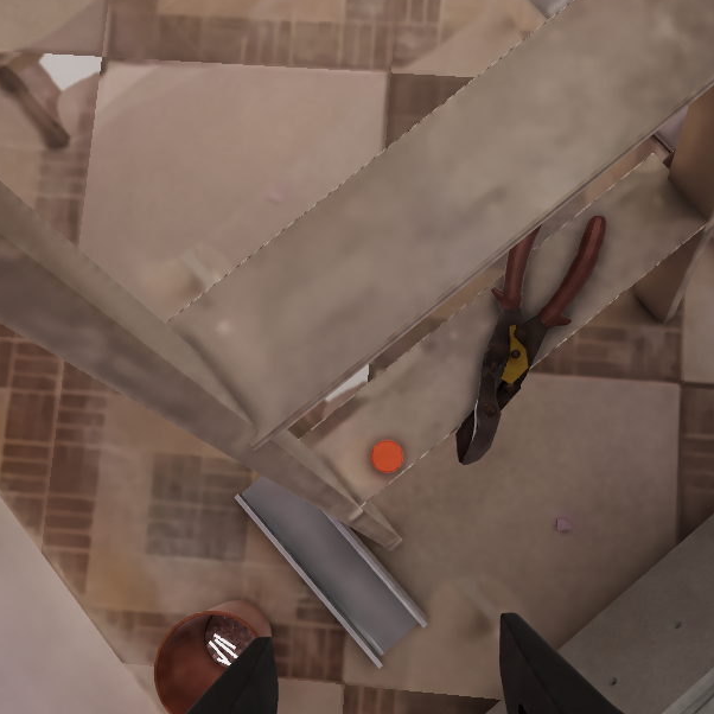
Query: Is the tin snips seen at (514, 345) leftward or rightward of the gripper? Answer in a sentence.
Result: That's right.
Query: Does reaching the step ladder seen at (623, 55) mean moving the hand left or right? Tell me briefly.
Result: Hmm, right.
Query: How far does the spot at (399, 204) lie from the point of view of this shot? Use centimetres. Answer in a sentence.
Result: It's about 29.6 cm away.
Query: Could you work out how far sideways the hand has to go to line up with the spot at (399, 204)? Use centimetres. Tell me briefly.
Result: Just about 1.0 cm to the right.
Query: vertical offset, wrist-cam image, gripper line to the step ladder seen at (623, 55)
Use centimetres. Tell me briefly.
Result: Approximately 15.0 cm up.
